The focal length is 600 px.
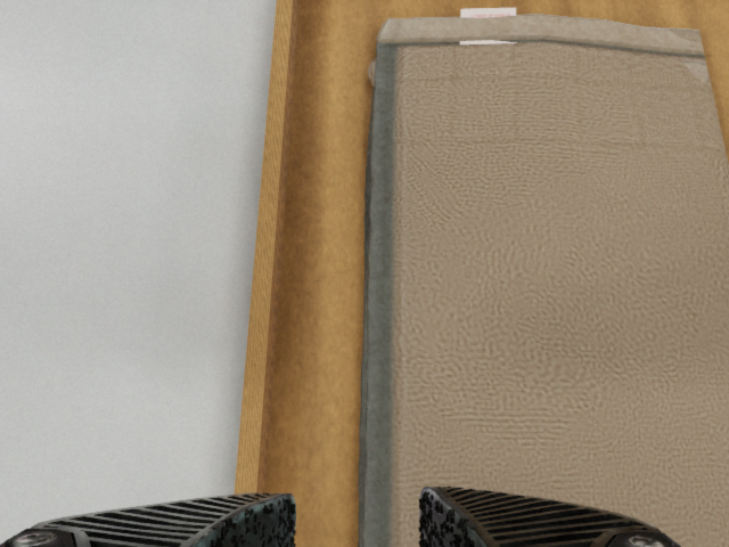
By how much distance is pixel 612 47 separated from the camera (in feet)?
0.95

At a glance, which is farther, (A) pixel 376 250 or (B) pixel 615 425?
(A) pixel 376 250

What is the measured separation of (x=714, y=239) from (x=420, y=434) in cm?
15.5

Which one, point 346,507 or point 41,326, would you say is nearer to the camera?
point 346,507

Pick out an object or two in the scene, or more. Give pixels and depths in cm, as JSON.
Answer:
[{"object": "wooden tray wall", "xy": [255, 348], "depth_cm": 23.7}]

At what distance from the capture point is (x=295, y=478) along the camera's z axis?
0.773ft

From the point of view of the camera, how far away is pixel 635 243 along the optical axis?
25.3 centimetres

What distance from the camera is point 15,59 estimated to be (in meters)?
0.32

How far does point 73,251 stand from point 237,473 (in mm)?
136

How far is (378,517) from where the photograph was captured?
0.723ft

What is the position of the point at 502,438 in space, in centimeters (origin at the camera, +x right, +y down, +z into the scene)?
(5.3, 6.3, 22.7)

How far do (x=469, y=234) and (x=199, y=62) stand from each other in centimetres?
17.3

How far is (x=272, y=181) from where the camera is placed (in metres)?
0.26

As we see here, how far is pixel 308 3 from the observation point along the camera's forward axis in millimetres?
320

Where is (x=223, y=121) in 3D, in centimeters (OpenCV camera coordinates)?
(-7.0, -7.6, 30.5)

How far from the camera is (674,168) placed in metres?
0.27

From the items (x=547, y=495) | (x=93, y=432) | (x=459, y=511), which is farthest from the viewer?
(x=93, y=432)

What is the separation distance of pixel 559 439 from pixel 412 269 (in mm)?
89
